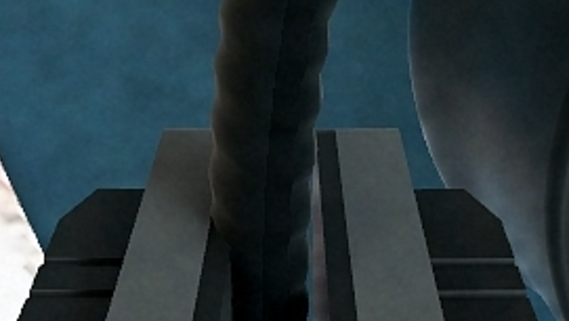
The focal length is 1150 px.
* **estimated depth of the spot at pixel [263, 221]:** 2.8 inches
* **estimated depth of the spot at pixel [387, 288]:** 2.8 inches
* **estimated depth of the spot at pixel [532, 131]:** 4.3 inches
* **estimated depth of the spot at pixel [544, 248]:** 4.3 inches
* **estimated depth of the spot at pixel [261, 202]:** 2.8 inches
